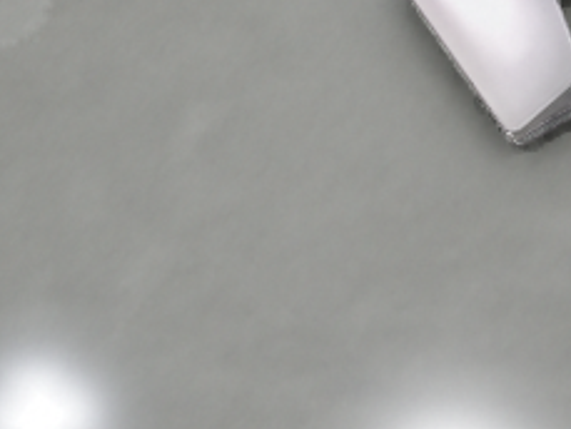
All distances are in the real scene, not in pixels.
Q: Measure how far pixel (497, 96) and pixel (465, 21) are from each other. No need to be exact.
A: 2 centimetres
Q: Measure how far pixel (547, 6) and pixel (514, 41) are from each other. No need to be exact.
A: 1 centimetre
Q: Let me know whether pixel (497, 96) is farther from the camera than 17 centimetres.
A: yes
